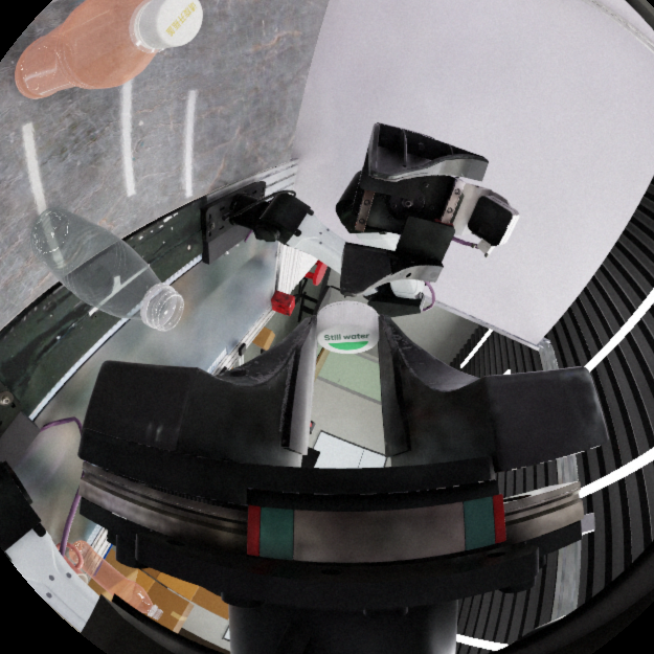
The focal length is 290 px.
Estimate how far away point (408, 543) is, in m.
0.02
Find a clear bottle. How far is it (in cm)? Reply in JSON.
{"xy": [105, 278], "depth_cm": 15.5}
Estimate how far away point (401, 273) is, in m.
0.26
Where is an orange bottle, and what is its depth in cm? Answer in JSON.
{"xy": [130, 61], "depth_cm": 8.2}
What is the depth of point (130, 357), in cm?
40.2
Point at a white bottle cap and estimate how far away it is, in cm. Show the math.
Position in the image: (333, 324)
Endpoints: (317, 327), (378, 327)
Apparent size = 378 − 317 = 61 px
Actual size ≈ 2.9 cm
Depth = focal length × actual size ÷ apparent size = 290 × 2.9 ÷ 61 = 13.8 cm
